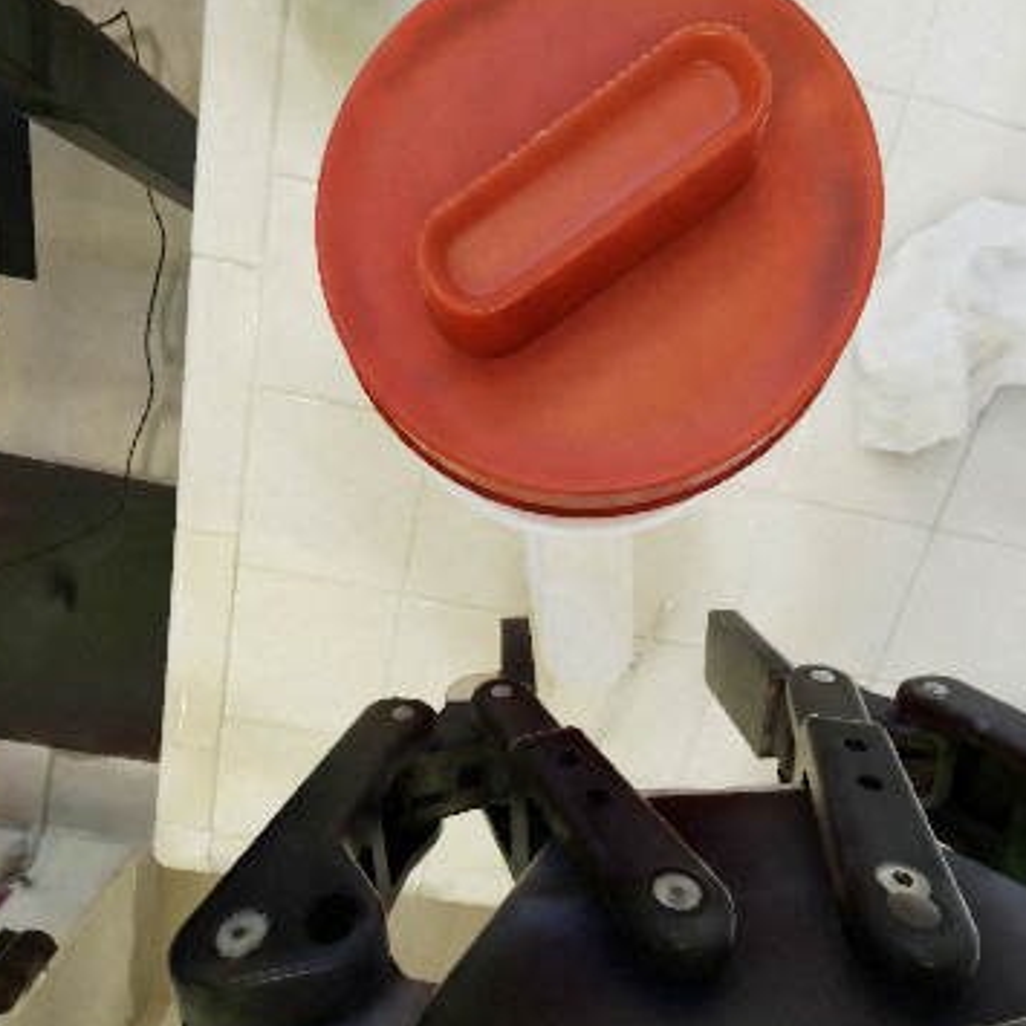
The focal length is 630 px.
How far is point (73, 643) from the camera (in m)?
1.371
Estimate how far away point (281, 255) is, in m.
0.346
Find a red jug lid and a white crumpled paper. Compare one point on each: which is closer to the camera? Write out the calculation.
Red jug lid: pixel (637, 267), depth ≈ 13.2 cm
White crumpled paper: pixel (1018, 325), depth ≈ 33.5 cm
Compare the depths: 13.2 < 33.5
Closer to the camera: red jug lid
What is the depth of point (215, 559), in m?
0.393
